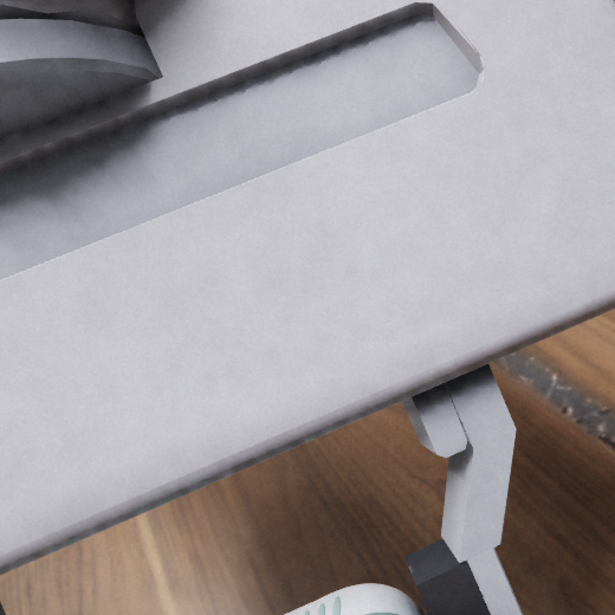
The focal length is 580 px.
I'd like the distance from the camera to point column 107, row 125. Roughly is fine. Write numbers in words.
Nine centimetres.
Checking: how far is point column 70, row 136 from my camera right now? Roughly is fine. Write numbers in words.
Nine centimetres.
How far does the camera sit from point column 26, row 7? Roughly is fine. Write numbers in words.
Nine centimetres.
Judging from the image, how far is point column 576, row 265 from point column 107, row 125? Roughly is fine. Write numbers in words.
Seven centimetres.
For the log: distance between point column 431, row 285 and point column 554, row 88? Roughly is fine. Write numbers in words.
Four centimetres.
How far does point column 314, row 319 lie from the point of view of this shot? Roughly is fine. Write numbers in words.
Nine centimetres.
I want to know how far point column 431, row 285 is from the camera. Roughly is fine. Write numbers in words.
Nine centimetres.
